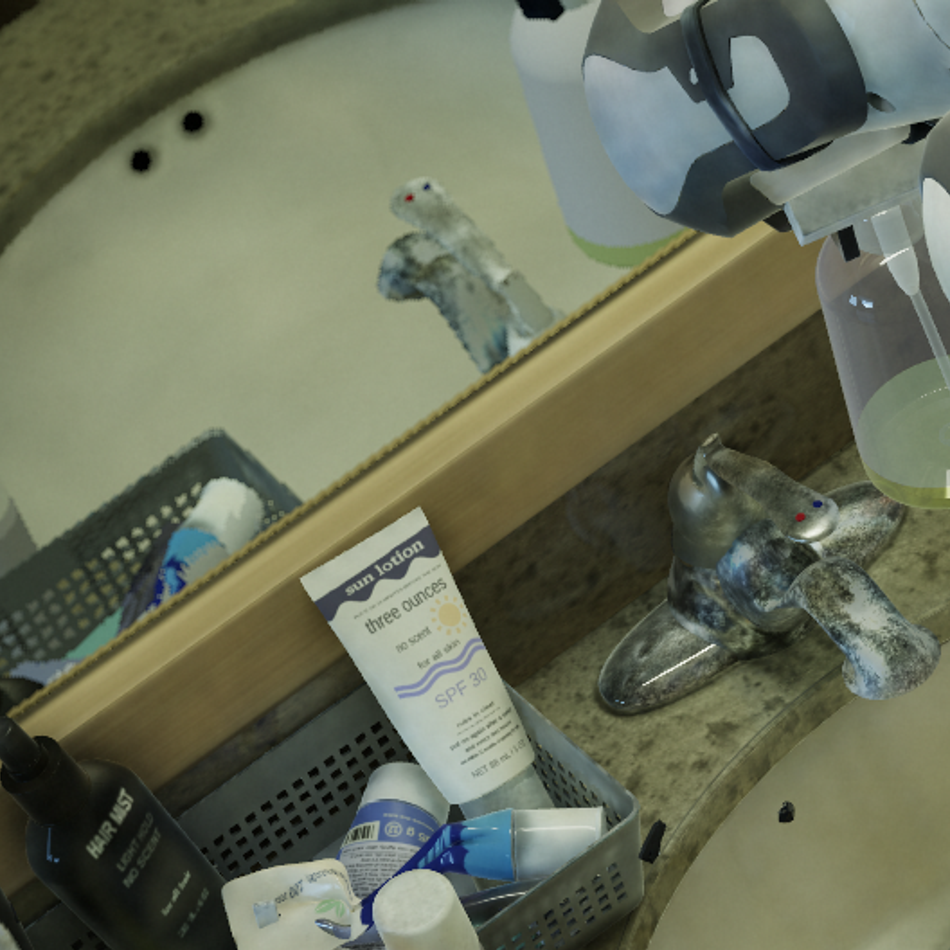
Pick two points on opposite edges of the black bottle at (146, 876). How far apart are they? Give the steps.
True size ≈ 5.5 cm
Endpoints: (93, 930), (187, 836)
Size in pixels = √((187 - 93)² + (930 - 836)²) = 133 px
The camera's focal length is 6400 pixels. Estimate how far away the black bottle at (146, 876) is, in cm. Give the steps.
Distance from the camera = focal length × true size / size in pixels = 6400 × 5.5 / 133 = 264.7 cm
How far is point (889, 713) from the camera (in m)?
2.767
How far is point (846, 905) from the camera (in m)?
2.802
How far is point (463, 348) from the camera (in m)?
2.680
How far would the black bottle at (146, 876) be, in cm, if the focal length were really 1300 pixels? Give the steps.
Distance from the camera = focal length × true size / size in pixels = 1300 × 5.5 / 133 = 53.8 cm
